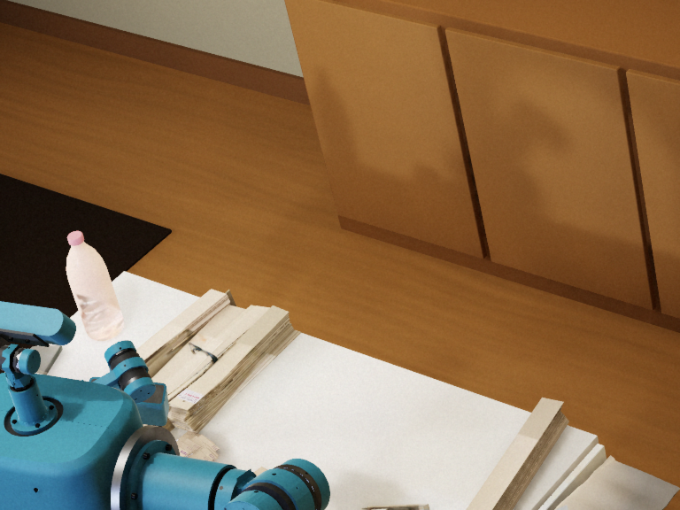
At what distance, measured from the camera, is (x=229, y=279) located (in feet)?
18.07

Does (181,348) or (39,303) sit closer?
(181,348)

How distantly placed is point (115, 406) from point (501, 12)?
175.8 centimetres

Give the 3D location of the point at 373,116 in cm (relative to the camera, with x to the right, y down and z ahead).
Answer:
(7.6, -31.7, 521.4)

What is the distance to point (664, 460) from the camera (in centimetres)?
469.4

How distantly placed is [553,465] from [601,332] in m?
1.02

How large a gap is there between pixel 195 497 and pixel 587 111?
68.67 inches

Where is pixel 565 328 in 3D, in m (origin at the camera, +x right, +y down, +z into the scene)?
(0.504, 0.163, 5.103)

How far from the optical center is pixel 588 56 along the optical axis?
467.9 centimetres

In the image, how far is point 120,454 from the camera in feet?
10.95

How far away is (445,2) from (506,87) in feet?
0.76

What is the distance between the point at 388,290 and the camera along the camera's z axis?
5343 millimetres

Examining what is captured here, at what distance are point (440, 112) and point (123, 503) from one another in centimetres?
192.7

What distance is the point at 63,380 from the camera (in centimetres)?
347.3

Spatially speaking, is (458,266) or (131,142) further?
(131,142)

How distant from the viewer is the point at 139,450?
3.36 metres

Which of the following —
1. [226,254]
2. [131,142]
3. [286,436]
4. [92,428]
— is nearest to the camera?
[92,428]

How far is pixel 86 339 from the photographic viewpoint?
15.309 feet

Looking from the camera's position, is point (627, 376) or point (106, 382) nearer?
point (106, 382)

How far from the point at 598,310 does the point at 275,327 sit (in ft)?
3.13

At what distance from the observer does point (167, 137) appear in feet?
19.93

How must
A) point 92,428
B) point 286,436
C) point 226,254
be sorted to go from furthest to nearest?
point 226,254 → point 286,436 → point 92,428

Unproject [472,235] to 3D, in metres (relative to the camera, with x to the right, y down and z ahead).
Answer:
(0.304, -0.044, 5.241)
